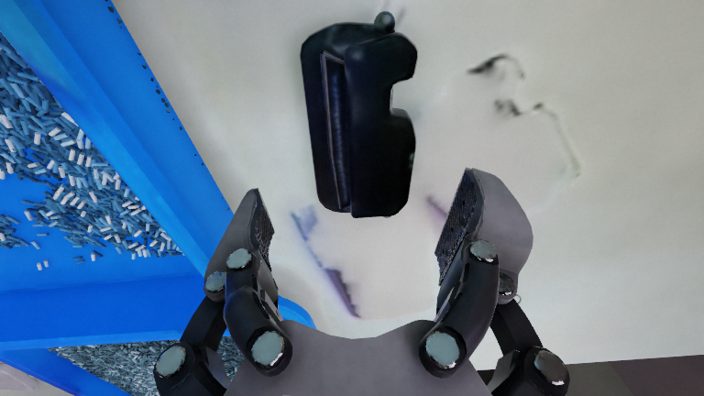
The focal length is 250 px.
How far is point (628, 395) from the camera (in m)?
0.912
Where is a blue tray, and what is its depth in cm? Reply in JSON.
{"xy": [63, 298], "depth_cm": 24.5}
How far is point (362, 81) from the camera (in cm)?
12.3
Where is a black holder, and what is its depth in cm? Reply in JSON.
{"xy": [346, 134], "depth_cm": 14.5}
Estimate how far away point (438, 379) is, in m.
0.062
